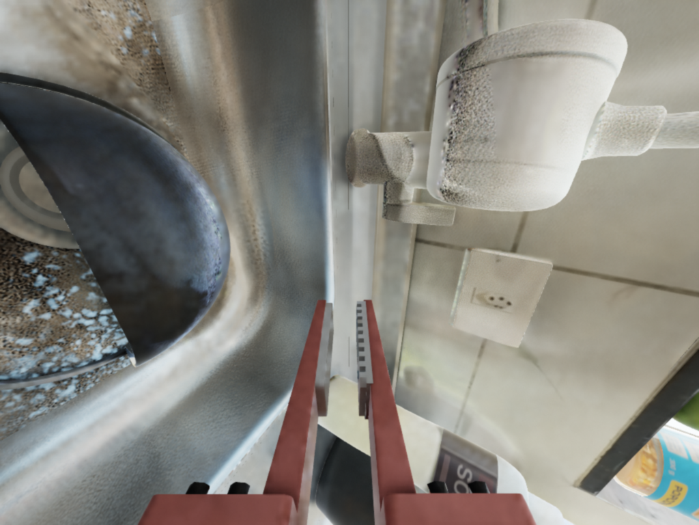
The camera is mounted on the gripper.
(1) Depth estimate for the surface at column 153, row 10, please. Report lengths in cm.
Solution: It's 17 centimeters away.
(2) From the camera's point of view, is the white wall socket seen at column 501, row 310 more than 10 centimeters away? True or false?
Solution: True
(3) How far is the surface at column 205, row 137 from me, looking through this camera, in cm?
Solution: Around 22 centimeters.
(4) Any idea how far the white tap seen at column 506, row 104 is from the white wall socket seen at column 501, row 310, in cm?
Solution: I'd say 23 centimeters.
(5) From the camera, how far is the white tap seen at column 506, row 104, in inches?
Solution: 5 inches or so.
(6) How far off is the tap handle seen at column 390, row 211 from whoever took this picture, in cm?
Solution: It's roughly 23 centimeters from the lens.
